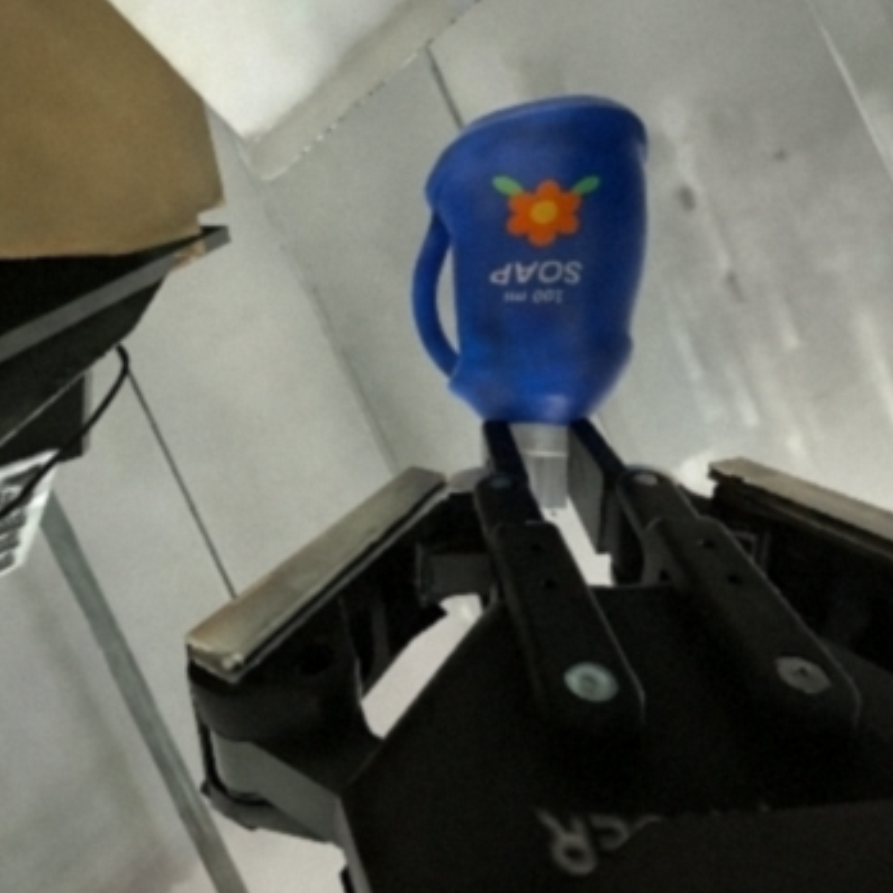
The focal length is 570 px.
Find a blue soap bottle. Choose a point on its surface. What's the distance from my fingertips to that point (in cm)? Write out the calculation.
Where the fingertips would meet: at (535, 453), depth ≈ 17.0 cm
Blue soap bottle: at (529, 291), depth ≈ 16.0 cm
Ahead = object depth - fingertip depth = 16.0 - 17.0 = -1.0 cm
Right of the fingertips ≈ -0.3 cm
Down from the fingertips ≈ -4.6 cm
Total distance = √(ahead² + right² + down²) = √((-1.0)² + (-0.3)² + (-4.6)²) = 4.7 cm
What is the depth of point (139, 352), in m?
0.825
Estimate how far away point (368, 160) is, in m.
1.017
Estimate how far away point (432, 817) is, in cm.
6.0
